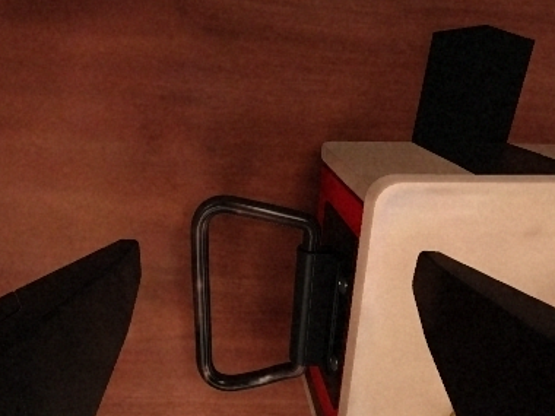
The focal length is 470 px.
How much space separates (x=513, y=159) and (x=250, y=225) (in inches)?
4.86

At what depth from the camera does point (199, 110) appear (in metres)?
0.223

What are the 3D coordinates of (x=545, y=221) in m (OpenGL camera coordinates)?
(0.080, -0.004, -0.147)

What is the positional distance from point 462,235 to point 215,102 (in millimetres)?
129

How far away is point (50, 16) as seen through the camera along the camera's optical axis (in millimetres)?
201

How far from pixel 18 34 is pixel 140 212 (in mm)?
94

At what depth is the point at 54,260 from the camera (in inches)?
9.27

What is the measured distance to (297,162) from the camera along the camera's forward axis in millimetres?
239

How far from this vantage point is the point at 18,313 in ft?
0.220

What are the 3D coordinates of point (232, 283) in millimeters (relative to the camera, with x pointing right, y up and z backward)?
(-25, -42, -255)

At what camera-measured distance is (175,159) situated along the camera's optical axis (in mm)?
229

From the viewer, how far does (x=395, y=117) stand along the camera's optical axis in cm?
23.9

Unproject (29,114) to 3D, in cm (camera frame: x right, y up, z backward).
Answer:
(-11.3, 4.2, -21.2)

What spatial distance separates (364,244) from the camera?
14.4cm

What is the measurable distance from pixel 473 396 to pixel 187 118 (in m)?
0.175

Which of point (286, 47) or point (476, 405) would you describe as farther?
point (286, 47)

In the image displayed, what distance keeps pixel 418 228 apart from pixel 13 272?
0.661 feet

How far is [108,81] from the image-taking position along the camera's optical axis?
0.698 ft

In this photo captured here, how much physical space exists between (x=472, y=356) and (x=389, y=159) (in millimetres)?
123
